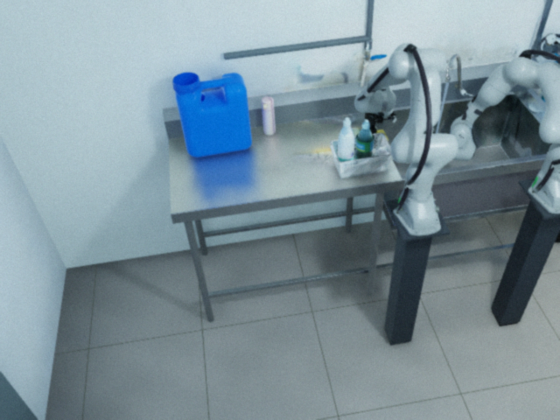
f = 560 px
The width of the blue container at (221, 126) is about 0.32 meters.
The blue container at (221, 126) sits 2.66 meters from the camera.
